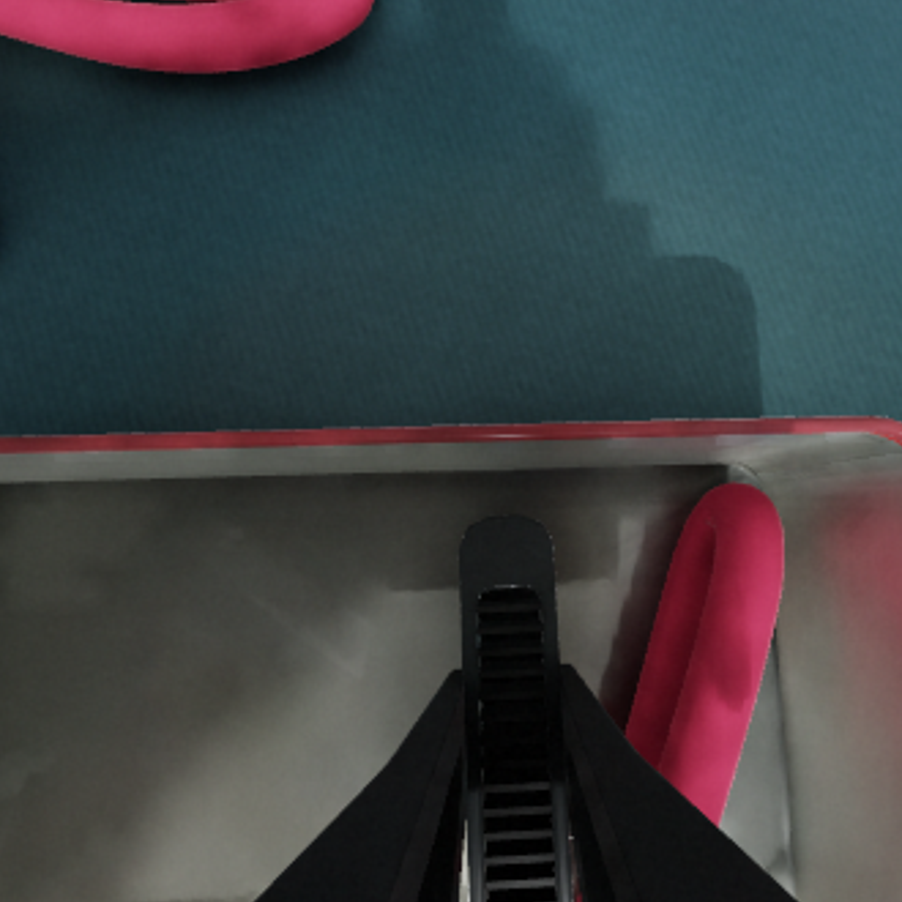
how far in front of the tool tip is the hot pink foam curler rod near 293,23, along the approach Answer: 9.3 cm
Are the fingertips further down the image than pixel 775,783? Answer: no
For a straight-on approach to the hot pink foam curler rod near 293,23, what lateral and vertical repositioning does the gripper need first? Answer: 6.2 cm left and 16.0 cm up
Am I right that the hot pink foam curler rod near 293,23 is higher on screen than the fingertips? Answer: yes
